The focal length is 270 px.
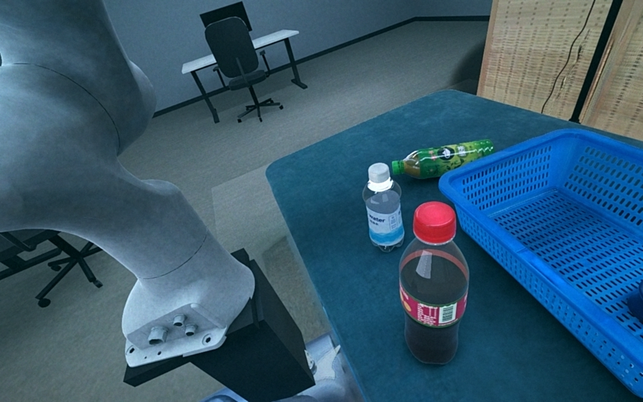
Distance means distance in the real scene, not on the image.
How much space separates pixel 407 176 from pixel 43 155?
23.46 inches

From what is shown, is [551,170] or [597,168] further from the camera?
[551,170]

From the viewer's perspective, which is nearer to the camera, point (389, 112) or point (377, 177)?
point (377, 177)

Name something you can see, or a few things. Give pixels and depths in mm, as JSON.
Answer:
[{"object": "blue basket", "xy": [579, 302], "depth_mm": 256}, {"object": "soda bottle", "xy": [442, 304], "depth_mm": 234}, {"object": "clear water bottle", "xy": [388, 232], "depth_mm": 442}]

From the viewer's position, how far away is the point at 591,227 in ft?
1.37

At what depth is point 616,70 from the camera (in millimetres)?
961

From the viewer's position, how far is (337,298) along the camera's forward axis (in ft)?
1.43

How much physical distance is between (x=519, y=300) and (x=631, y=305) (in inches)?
4.40

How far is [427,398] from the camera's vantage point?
312 millimetres

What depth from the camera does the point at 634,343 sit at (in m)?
0.22

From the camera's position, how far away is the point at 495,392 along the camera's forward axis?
30.2 centimetres

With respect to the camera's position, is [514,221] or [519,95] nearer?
[514,221]

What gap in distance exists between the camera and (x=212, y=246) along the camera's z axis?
39.5cm

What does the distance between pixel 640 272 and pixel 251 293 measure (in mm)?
556

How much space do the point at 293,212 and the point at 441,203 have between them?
45.0 centimetres

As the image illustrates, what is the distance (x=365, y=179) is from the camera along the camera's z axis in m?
0.66

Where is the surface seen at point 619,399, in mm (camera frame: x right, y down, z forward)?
(306, 204, 274)

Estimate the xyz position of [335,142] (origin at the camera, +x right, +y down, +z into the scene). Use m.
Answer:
(0.044, -0.183, 0.841)
